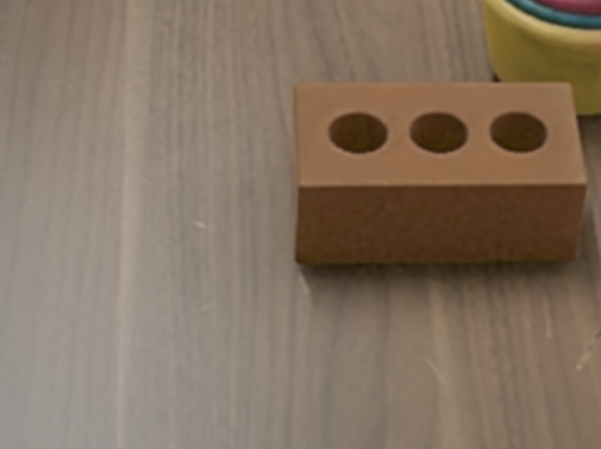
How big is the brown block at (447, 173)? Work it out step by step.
Actual span ≈ 10.2 cm
Endpoints: (291, 173), (585, 173)
Span in pixels = 585 − 291 = 294 px
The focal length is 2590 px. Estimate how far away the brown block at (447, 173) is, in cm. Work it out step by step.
Distance = focal length × actual span ÷ span in pixels = 2590 × 10.2 ÷ 294 = 89.9 cm
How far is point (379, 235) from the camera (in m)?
0.904
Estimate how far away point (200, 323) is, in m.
0.885
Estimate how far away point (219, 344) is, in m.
0.878
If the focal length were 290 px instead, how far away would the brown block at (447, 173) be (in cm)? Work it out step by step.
Distance = focal length × actual span ÷ span in pixels = 290 × 10.2 ÷ 294 = 10.1 cm
